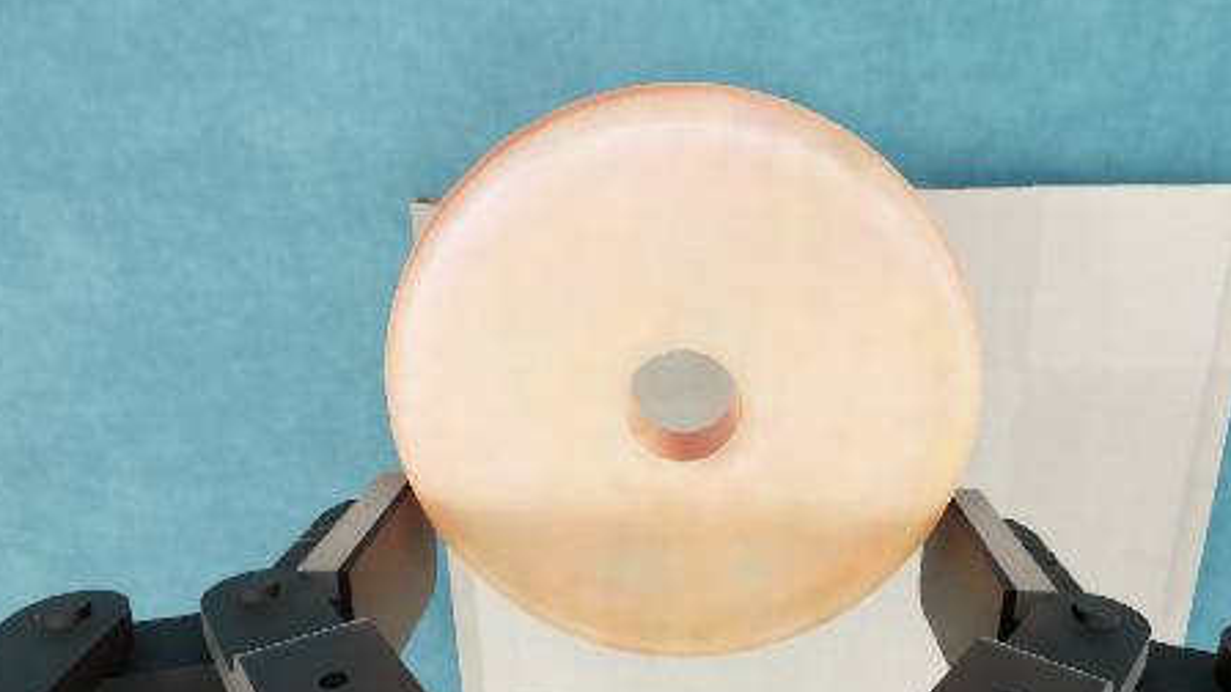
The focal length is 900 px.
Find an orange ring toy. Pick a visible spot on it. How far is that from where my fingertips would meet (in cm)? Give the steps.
Where the fingertips would meet: pixel (679, 524), depth: about 15.3 cm
Orange ring toy: pixel (803, 297), depth: about 12.5 cm
Forward = object depth - fingertip depth = 12.5 - 15.3 = -2.8 cm
Right of the fingertips: about 1.7 cm
Down from the fingertips: about -3.5 cm
Total distance = sqrt(forward^2 + right^2 + down^2) = sqrt((-2.8)^2 + 1.7^2 + (-3.5)^2) = 4.8 cm
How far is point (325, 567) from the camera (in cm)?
11.2
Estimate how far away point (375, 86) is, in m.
0.229
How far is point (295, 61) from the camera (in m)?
0.227
